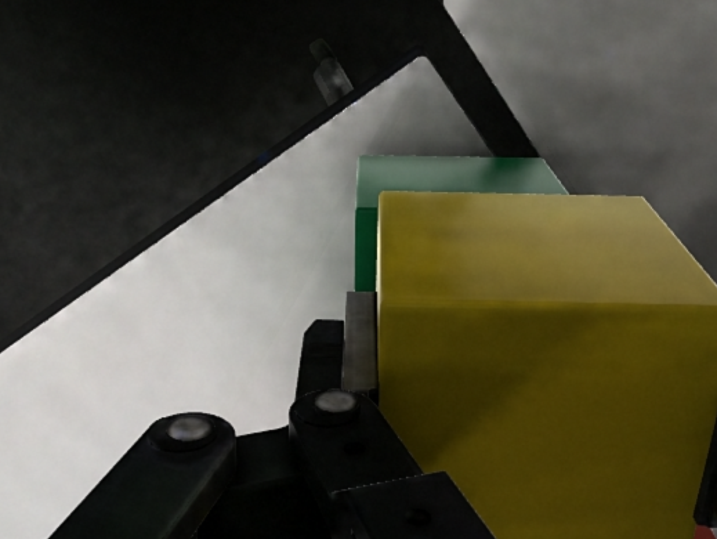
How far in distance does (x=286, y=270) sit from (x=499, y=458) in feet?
0.433

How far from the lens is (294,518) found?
121 mm

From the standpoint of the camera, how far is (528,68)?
0.239 metres

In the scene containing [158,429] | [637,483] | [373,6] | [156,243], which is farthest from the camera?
[373,6]

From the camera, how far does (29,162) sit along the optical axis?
39.59 inches

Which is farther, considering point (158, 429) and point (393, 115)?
point (393, 115)

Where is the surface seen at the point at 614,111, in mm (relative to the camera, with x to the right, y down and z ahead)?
(67, -41, 243)

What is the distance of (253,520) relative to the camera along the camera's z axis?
0.119 metres

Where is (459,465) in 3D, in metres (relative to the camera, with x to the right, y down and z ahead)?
(0.015, 0.029, 0.138)

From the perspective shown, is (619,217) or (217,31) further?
(217,31)

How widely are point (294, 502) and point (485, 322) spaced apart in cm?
3.5

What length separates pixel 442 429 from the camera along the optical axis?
0.135m

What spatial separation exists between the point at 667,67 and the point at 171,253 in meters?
0.141

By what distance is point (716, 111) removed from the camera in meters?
0.243

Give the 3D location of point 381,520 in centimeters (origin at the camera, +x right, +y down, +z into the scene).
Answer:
(0.2, 2.5, 9.4)

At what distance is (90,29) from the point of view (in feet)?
3.136

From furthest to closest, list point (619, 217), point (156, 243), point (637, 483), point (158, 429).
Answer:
point (156, 243)
point (619, 217)
point (637, 483)
point (158, 429)

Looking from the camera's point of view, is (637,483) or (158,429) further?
(637,483)

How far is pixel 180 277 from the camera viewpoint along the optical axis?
26.1 cm

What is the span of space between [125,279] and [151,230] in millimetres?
788

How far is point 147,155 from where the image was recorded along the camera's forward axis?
1001 millimetres

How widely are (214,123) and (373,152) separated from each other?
0.767 metres

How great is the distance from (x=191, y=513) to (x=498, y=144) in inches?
36.14
